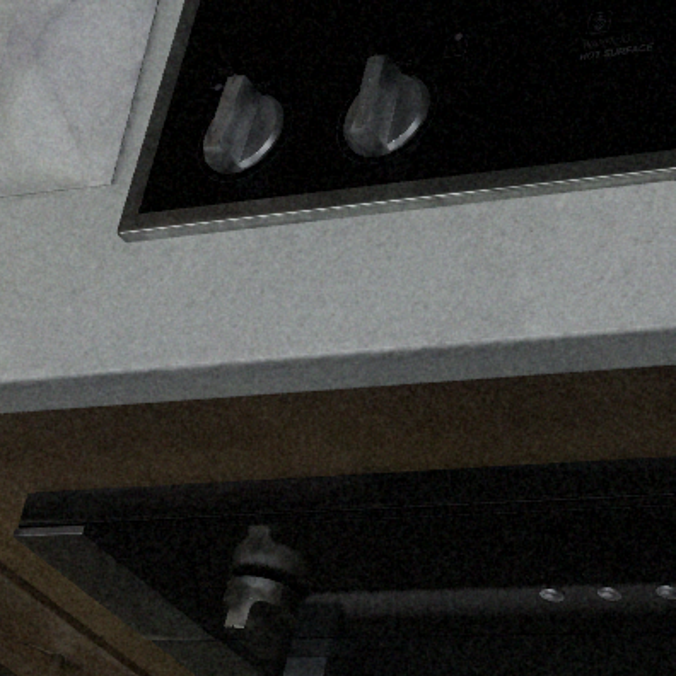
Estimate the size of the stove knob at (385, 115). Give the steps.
Physical size ≈ 4.0 cm
Opposite edges: (370, 156), (402, 73)
Apparent size = √((402 - 370)² + (156 - 73)²) = 89 px
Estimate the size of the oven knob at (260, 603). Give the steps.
Physical size ≈ 4.0 cm
Opposite edges: (248, 650), (269, 573)
Apparent size = √((269 - 248)² + (650 - 573)²) = 80 px
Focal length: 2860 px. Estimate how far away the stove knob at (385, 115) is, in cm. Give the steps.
Distance from the camera = focal length × physical size / apparent size = 2860 × 4.0 / 89 = 128.5 cm
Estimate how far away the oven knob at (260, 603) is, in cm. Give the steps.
Distance from the camera = focal length × physical size / apparent size = 2860 × 4.0 / 80 = 143.0 cm
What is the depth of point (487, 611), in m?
1.373
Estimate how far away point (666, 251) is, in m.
1.112
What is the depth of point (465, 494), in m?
1.289
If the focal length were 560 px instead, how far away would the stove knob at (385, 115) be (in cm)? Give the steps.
Distance from the camera = focal length × physical size / apparent size = 560 × 4.0 / 89 = 25.2 cm
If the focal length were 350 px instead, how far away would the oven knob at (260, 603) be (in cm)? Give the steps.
Distance from the camera = focal length × physical size / apparent size = 350 × 4.0 / 80 = 17.5 cm
